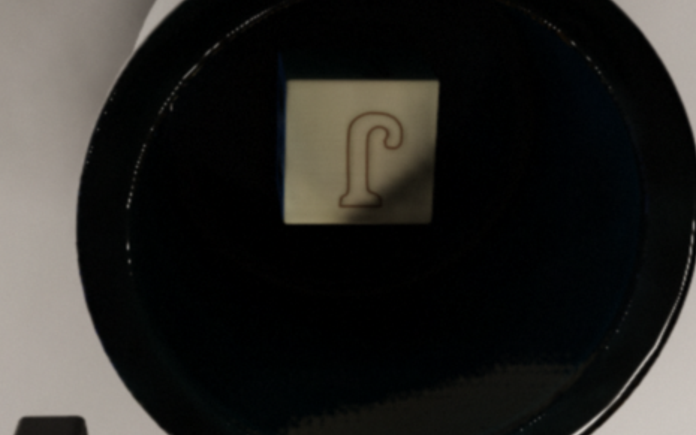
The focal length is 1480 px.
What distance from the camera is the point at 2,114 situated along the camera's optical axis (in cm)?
32.8

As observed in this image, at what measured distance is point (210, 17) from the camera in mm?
232

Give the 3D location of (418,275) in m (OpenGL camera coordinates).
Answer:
(0.015, -0.013, -0.331)

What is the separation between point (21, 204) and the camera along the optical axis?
13.17 inches

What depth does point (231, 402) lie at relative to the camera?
10.31 inches

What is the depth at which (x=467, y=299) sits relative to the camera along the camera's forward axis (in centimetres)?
31.3

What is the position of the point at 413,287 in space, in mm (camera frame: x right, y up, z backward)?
(14, -16, -330)

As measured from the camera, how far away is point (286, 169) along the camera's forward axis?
11.46 inches

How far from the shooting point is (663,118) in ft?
0.800

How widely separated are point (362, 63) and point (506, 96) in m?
0.037

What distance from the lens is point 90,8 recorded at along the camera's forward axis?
32.2cm

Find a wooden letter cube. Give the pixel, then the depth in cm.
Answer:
(373,108), 28.9 cm

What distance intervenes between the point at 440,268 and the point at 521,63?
48 mm

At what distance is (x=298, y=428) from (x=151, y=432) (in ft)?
0.317

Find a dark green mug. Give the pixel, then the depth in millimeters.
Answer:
(418, 331), 311 millimeters

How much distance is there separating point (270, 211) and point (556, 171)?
0.203ft
